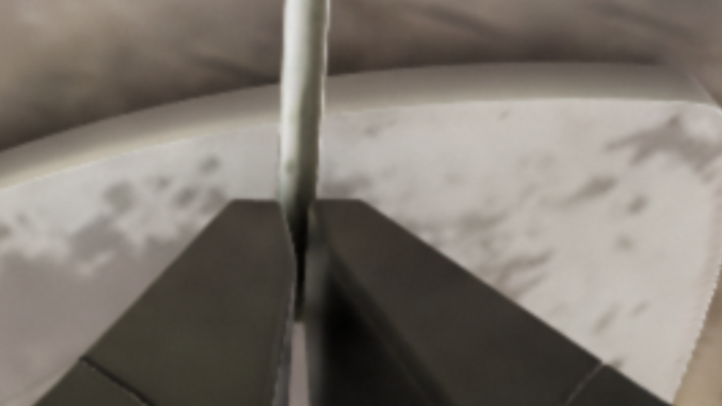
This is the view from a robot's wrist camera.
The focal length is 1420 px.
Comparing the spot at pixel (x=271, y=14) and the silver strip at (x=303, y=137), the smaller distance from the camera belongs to the silver strip at (x=303, y=137).
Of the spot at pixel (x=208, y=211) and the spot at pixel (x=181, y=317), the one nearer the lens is the spot at pixel (x=181, y=317).
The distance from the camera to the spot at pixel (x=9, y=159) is 13.7 centimetres.
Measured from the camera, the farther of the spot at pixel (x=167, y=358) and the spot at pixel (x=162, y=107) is the spot at pixel (x=162, y=107).
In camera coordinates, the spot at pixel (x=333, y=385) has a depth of 9.5 centimetres.
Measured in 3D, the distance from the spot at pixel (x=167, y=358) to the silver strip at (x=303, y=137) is 3.3 centimetres.
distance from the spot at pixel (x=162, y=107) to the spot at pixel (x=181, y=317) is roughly 6.0 centimetres
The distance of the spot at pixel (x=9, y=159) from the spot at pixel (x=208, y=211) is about 2.1 centimetres.
